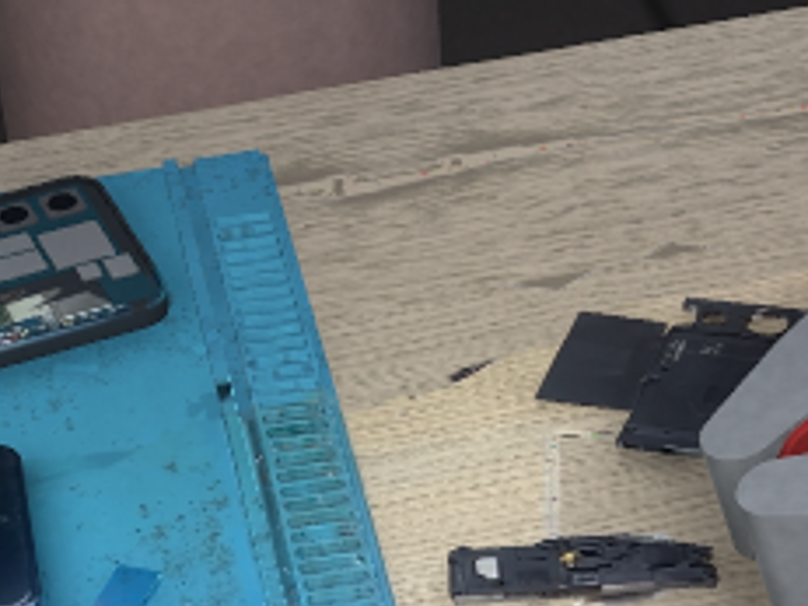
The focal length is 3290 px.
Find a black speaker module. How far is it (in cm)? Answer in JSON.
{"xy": [529, 579], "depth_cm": 83.1}
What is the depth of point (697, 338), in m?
0.91
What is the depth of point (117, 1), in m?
1.07
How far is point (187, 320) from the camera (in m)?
0.93
